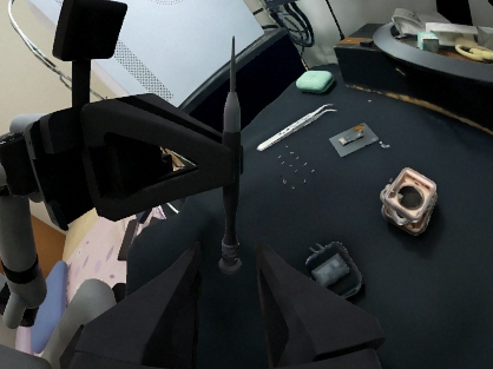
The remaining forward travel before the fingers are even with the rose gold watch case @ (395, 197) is 0.03 metres.
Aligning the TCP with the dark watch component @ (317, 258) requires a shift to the right.
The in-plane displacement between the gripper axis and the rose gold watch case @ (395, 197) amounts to 0.12 metres right and 0.02 metres up.
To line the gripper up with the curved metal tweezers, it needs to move 0.07 metres right.
